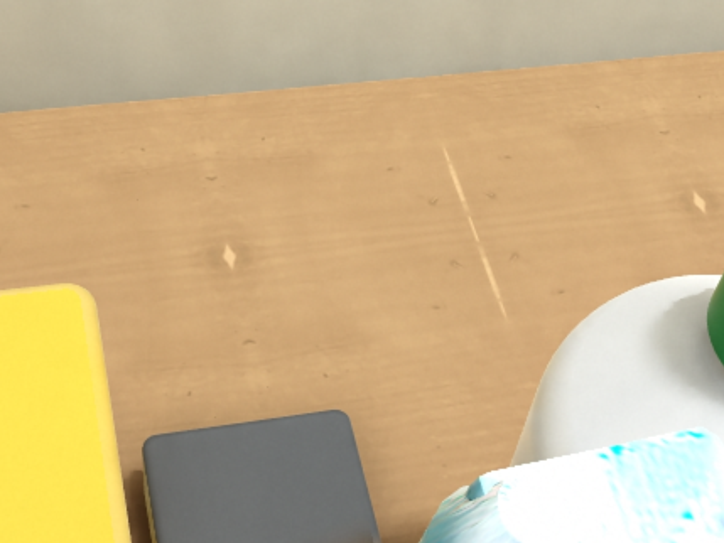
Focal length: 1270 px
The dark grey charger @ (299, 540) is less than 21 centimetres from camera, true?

no

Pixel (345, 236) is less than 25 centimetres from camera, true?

no

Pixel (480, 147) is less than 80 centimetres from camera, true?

yes

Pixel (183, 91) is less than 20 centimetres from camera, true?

no

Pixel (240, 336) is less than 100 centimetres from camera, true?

yes

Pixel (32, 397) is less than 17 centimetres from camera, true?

no

